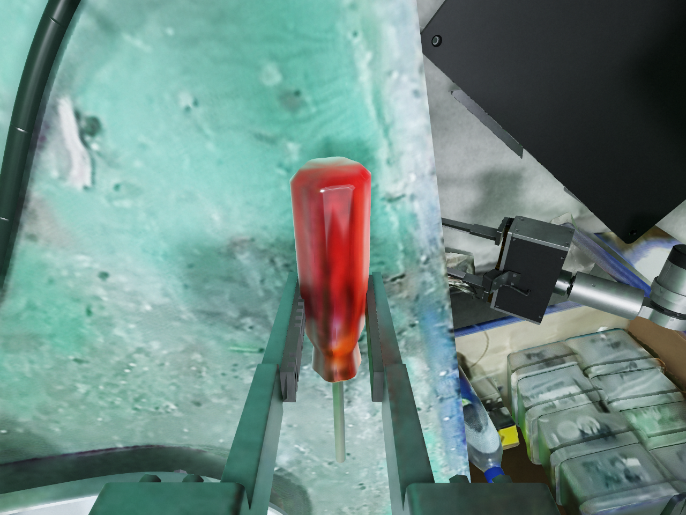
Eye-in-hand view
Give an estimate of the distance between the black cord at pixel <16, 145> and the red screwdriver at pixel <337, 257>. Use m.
0.114m

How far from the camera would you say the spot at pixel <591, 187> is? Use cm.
60.6cm

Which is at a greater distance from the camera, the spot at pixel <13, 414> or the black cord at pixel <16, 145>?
The spot at pixel <13, 414>

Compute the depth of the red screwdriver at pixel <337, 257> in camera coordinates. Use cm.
12.7cm

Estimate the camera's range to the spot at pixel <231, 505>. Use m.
0.070m

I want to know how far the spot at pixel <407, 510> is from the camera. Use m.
0.072m

